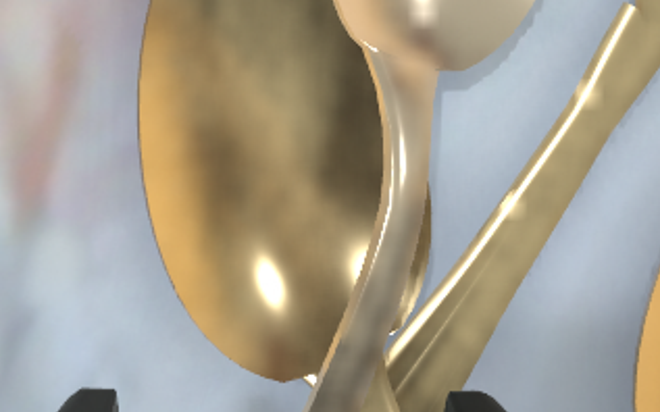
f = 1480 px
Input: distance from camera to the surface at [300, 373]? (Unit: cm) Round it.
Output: Roughly 17 centimetres.
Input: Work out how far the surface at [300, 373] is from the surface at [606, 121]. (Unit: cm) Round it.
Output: Roughly 5 centimetres.
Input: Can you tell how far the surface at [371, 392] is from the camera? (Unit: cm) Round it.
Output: Roughly 17 centimetres.
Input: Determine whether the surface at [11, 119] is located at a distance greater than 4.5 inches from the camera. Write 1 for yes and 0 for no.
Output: 1
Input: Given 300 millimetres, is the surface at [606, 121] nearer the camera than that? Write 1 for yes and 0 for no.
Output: 1
